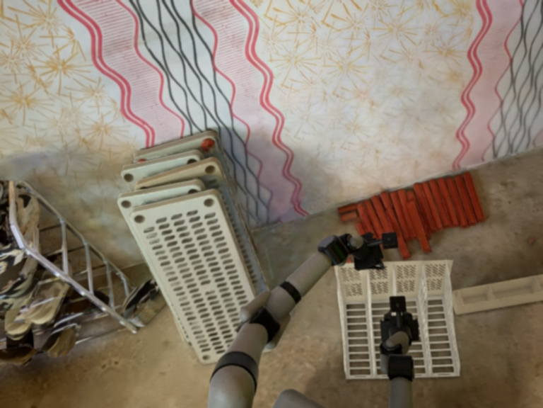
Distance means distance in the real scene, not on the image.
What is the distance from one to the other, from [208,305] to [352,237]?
0.505 metres

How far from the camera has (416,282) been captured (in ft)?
5.162

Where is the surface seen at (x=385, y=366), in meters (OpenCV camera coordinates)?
(0.282, 0.401, 1.241)

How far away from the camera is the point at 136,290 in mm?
1780

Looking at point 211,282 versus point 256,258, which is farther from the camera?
point 256,258

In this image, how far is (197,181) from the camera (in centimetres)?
136.3

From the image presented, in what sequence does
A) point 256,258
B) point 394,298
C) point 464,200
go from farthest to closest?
point 464,200
point 256,258
point 394,298

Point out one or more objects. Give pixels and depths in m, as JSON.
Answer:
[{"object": "white plastic rack", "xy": [448, 301], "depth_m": 1.516}, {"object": "cream narrow compartment tray", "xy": [480, 293], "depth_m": 1.617}, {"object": "metal rack", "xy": [63, 277], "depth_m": 1.414}]

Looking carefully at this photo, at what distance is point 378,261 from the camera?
1407mm

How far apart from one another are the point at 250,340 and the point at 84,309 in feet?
2.715

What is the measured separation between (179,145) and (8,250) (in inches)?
20.41

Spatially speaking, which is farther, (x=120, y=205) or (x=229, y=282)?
(x=229, y=282)

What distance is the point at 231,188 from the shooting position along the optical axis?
158.7cm

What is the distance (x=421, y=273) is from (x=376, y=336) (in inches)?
10.59

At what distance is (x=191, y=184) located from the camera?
135.4cm

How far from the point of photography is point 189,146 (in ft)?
4.735

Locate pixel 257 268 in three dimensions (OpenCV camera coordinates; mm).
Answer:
(-46, 204, 1606)

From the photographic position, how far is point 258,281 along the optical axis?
64.41 inches
